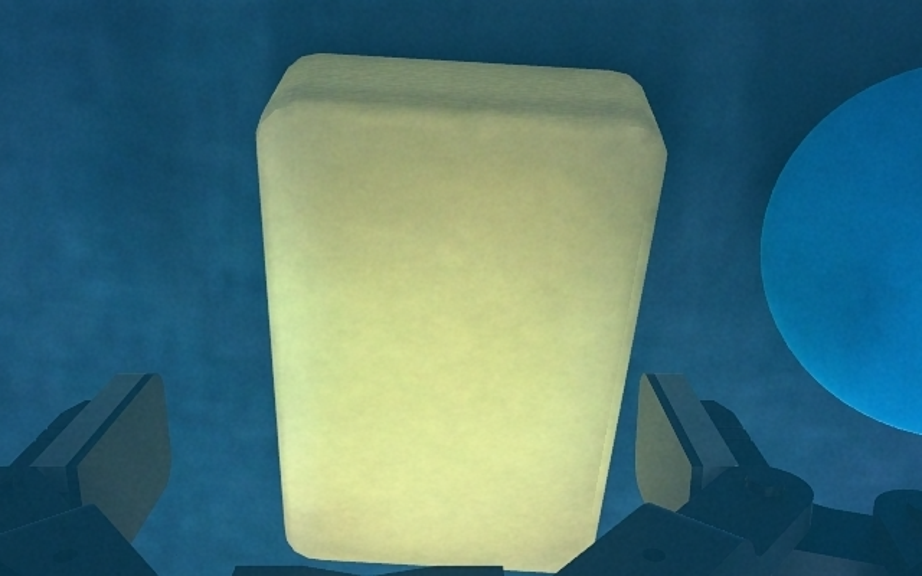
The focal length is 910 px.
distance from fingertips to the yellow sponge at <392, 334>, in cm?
Looks like 1.4 centimeters.
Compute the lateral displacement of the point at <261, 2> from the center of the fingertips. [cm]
Roughly 2.6 centimeters left.
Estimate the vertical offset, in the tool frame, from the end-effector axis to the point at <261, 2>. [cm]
For the arm to point straight at the point at <261, 2>, its up/down shift in the tool frame is 7.3 centimeters up.
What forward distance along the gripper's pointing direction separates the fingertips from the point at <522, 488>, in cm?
Looks like 1.6 centimeters.
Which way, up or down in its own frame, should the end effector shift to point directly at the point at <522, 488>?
In the end effector's frame, the vertical direction toward the point at <522, 488> is down.
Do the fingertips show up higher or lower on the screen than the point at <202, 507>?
In the shot, the fingertips appear higher than the point at <202, 507>.
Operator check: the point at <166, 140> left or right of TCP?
I'd say left.
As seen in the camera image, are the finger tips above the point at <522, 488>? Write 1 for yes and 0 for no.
1.
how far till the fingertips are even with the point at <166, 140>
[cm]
Estimated 2.8 centimeters.
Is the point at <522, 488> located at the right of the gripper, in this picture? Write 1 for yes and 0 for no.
1
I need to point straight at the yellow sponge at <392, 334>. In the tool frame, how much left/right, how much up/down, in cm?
The gripper should go 0.2 centimeters left and 1.2 centimeters up.
